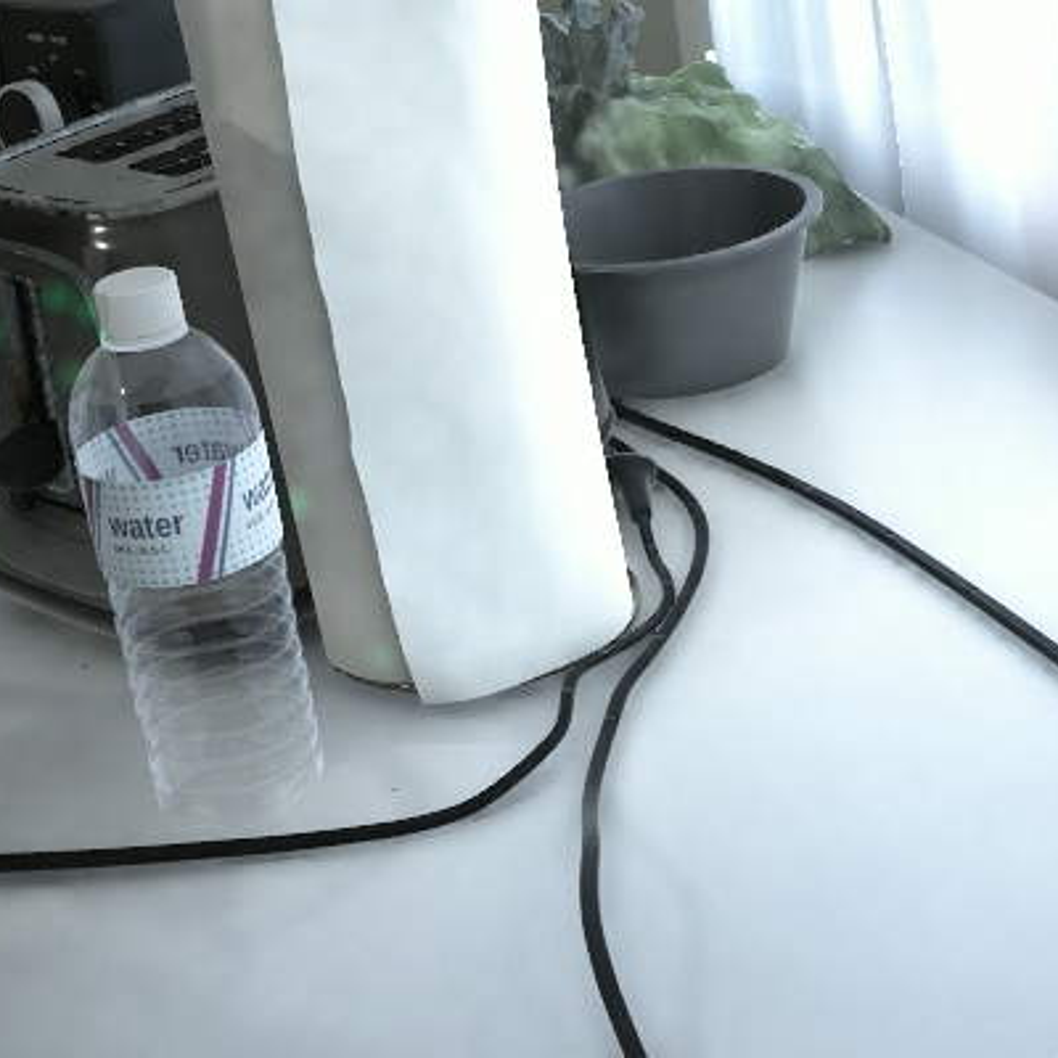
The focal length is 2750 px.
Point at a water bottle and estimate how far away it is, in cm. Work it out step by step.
Pixel: (144, 469)
Edges: (147, 344), (244, 827)
Size in the image = √((244 − 147)² + (827 − 344)²) = 493 px
Actual size ≈ 17.3 cm
Depth = focal length × actual size / size in the image = 2750 × 17.3 / 493 = 96.5 cm
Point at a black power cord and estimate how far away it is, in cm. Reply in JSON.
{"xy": [636, 477], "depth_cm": 115.4}
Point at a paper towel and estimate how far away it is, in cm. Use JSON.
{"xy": [448, 107], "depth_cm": 92.7}
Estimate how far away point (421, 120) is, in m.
0.93
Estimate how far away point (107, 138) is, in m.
1.13
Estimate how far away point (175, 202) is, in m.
1.03
